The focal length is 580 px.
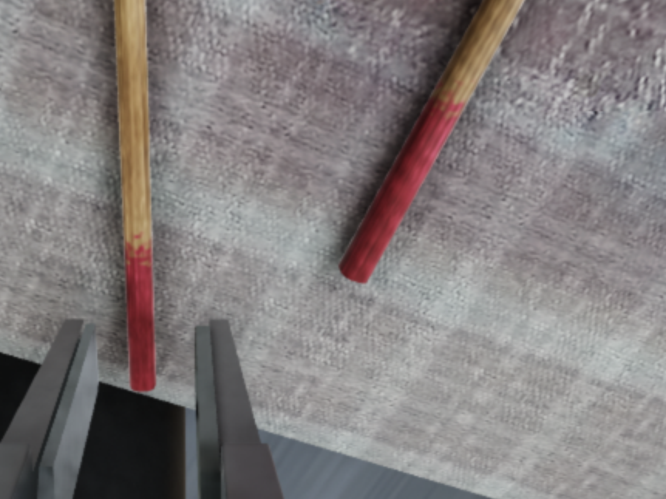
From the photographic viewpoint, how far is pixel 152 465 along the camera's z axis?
277 mm

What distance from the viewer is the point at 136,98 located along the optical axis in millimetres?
105

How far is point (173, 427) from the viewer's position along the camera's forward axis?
30.2 centimetres

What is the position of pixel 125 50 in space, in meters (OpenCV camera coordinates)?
(-0.040, -0.038, 0.099)

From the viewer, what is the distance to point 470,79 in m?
0.120

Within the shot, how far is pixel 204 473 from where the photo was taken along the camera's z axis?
3.55 inches

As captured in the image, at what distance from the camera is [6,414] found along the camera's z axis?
25.0 centimetres

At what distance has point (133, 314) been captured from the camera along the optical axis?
133 mm

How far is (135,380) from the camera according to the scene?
0.471 feet

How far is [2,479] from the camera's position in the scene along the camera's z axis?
0.075 meters
